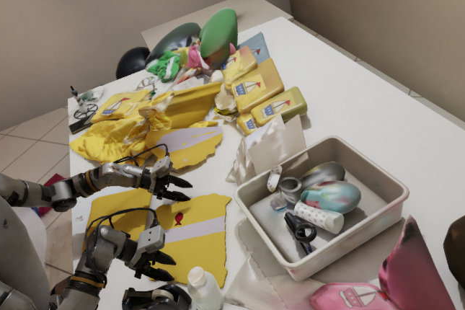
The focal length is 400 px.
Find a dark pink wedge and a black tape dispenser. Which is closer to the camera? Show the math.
Dark pink wedge: pixel (400, 268), depth ~ 73.3 cm
Black tape dispenser: pixel (162, 309), depth ~ 84.7 cm
Comparison: 73.3 < 84.7
Closer: dark pink wedge
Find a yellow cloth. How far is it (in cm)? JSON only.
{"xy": [197, 141], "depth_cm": 132.3}
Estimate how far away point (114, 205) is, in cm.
120.2
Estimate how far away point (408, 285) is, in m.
0.71
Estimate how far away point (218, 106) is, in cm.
146.3
